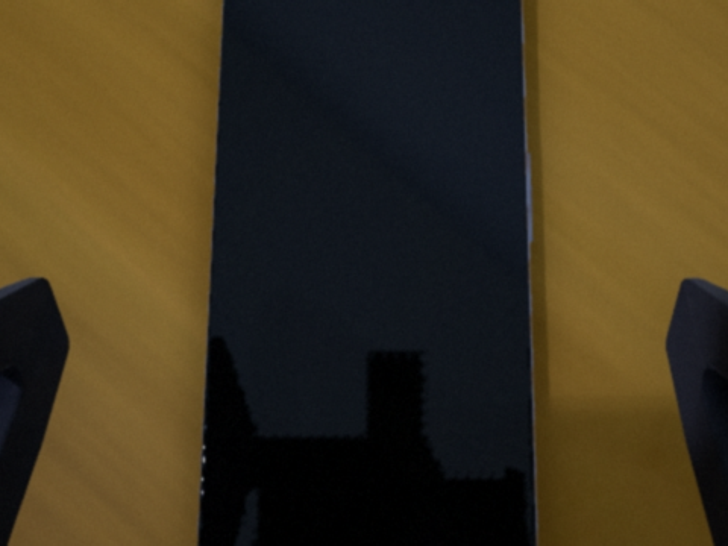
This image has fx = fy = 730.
How far is the point at (251, 425) from the point at (473, 94)?
A. 0.7 inches
B. 3.6 inches
C. 1.3 inches
D. 2.1 inches
B
How far does the point at (398, 460) lie from the point of view of this shot?
A. 32.7 inches
B. 10.9 inches
C. 6.3 inches
D. 18.9 inches
C
The point at (275, 176) is less than 4 inches from camera, true?
A. Yes
B. No
B
So how far away from us is the point at (442, 385) in this picture?
A. 6.4 inches
B. 10.1 inches
A
Length of the straight line joining the point at (270, 23) and the point at (492, 428)?
A. 4.3 inches
B. 2.4 inches
A
What's the camera depth reading for the point at (492, 428)?
A. 9.4 inches
B. 6.3 inches
C. 14.0 inches
B
Can you tell how far the point at (270, 23) is from the camera?
A. 3.1 inches
B. 2.0 inches
C. 7.1 inches
D. 4.7 inches
C
Where along the depth axis is the point at (251, 425), counting from the camera?
A. 14.7 inches
B. 22.2 inches
C. 6.5 inches
D. 9.7 inches
C
